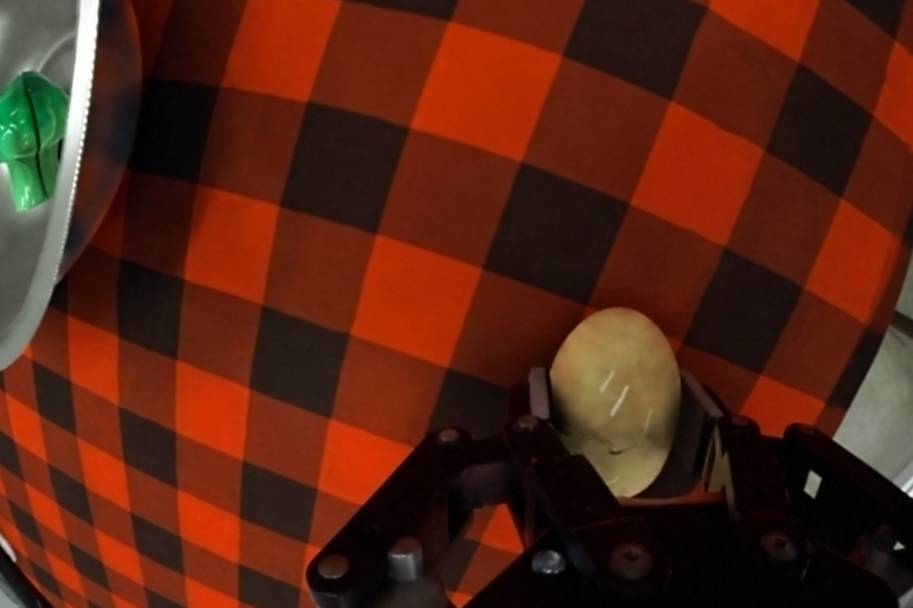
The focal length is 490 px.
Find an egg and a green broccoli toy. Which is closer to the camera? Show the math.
Egg: pixel (596, 388), depth ~ 13.6 cm
Green broccoli toy: pixel (4, 143), depth ~ 10.4 cm
Compare the depths: 10.4 < 13.6
Answer: green broccoli toy
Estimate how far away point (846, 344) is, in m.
0.178
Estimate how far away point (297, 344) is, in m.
0.186
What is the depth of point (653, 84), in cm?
14.4
